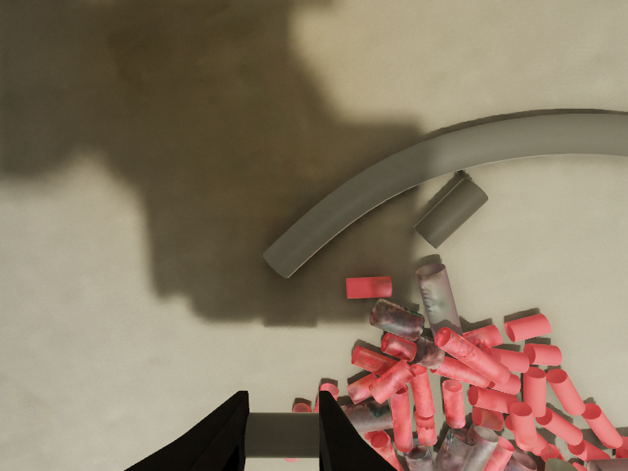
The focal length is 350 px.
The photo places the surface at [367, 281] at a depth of 13.6 cm.
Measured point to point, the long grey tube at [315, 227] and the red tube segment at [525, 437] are 12.0 cm apart.
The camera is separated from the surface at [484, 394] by 14.6 cm.
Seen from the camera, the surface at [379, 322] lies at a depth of 13.4 cm.
